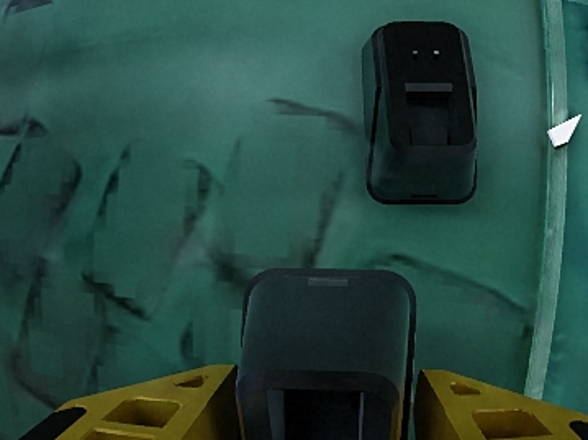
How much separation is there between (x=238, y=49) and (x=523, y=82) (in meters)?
0.114

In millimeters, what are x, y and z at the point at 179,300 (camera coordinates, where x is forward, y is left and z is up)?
(185, 48, -33)

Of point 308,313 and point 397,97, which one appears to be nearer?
point 308,313

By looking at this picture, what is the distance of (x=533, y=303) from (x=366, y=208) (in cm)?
7.6

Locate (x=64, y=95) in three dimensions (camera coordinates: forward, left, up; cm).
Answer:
(19.7, 10.9, 6.3)

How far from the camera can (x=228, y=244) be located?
181 mm

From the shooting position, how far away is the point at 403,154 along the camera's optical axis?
127mm

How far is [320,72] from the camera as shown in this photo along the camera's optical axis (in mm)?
175

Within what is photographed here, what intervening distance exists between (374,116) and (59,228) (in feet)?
0.488

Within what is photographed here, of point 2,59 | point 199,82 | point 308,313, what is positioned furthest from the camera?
point 2,59

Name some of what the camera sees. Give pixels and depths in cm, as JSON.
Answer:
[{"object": "dock", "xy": [292, 411], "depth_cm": 8.1}]

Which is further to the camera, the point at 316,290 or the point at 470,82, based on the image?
the point at 470,82

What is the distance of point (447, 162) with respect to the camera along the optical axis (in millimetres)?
130

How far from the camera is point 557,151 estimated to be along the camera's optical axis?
0.153 meters

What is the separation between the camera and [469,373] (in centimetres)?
16.3

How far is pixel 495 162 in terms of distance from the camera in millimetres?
162

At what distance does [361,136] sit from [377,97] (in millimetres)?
30

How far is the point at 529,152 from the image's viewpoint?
16.0cm
